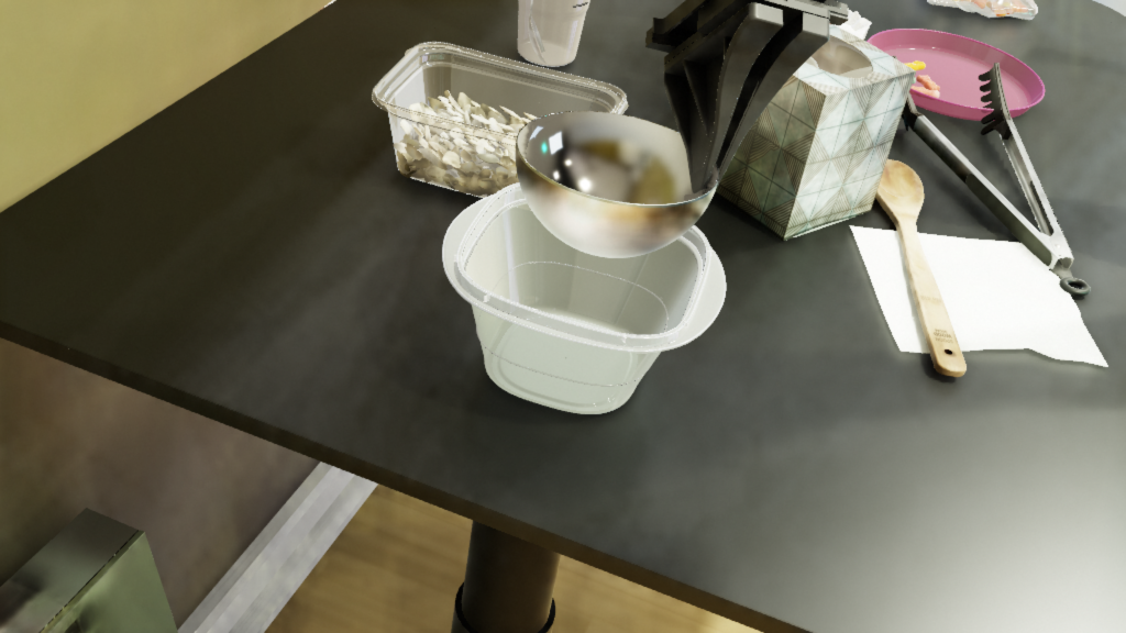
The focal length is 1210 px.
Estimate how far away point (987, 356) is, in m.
0.886
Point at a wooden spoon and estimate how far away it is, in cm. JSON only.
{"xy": [896, 189], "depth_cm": 105.9}
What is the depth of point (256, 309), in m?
0.809
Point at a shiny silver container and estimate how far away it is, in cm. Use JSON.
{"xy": [594, 160], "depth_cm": 78.1}
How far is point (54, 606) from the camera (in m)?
1.000
